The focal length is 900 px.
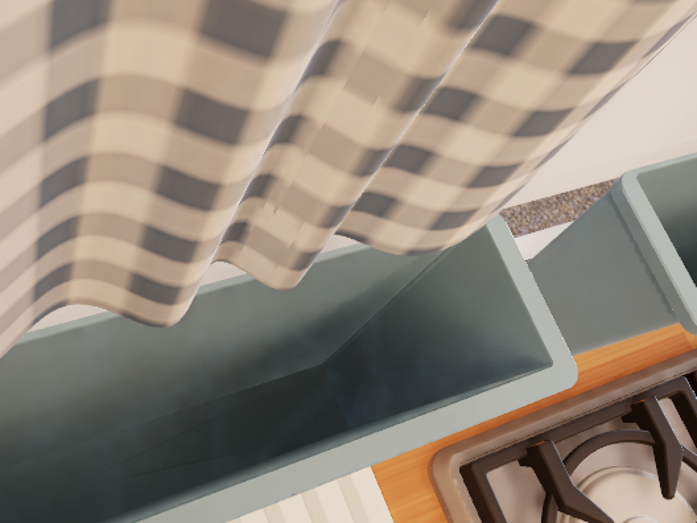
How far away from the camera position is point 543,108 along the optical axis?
0.15 meters

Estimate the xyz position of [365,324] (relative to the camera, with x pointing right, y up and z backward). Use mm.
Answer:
(6, -23, -327)

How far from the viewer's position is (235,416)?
0.34m

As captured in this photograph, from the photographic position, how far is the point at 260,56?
10.1cm

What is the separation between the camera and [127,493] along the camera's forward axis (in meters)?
0.32

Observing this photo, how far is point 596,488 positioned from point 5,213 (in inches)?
14.24

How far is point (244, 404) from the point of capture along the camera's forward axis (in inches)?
13.66

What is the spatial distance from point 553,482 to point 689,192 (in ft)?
0.46

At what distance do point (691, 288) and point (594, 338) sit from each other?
0.183 ft

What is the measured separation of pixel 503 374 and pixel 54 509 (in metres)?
0.16

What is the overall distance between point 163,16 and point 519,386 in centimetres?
16.8

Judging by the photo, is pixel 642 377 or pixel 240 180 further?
pixel 642 377

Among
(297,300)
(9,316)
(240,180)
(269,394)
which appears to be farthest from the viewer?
(269,394)

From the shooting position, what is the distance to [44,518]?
1.006 feet

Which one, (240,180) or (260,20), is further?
(240,180)

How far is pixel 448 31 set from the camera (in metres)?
0.11

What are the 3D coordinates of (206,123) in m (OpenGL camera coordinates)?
(-0.018, 0.017, -0.113)

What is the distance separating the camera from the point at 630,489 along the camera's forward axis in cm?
42.5

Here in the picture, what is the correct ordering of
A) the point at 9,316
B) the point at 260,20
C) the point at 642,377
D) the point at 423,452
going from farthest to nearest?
the point at 642,377 > the point at 423,452 > the point at 9,316 > the point at 260,20

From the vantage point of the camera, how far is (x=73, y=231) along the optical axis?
14.1cm

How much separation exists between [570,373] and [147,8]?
0.596ft

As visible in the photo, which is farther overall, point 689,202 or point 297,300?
point 689,202

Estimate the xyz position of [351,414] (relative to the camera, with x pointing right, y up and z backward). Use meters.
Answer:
(0.001, -0.060, -0.353)
